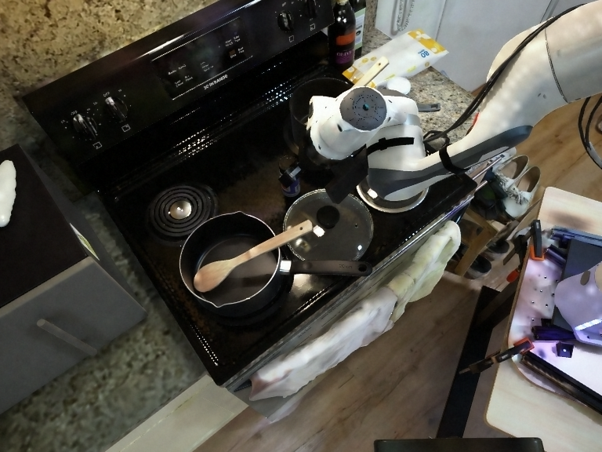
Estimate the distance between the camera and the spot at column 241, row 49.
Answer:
~100.7 centimeters
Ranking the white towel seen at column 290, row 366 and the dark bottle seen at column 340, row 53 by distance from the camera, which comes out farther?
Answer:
the dark bottle
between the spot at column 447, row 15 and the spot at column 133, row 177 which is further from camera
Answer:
the spot at column 447, row 15
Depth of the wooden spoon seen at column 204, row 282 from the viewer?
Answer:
~89.5 centimeters
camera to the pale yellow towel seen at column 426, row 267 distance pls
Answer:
~101.0 centimeters
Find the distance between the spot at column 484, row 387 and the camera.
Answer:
~163.6 centimeters
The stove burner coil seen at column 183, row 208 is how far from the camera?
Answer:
~102.4 centimeters
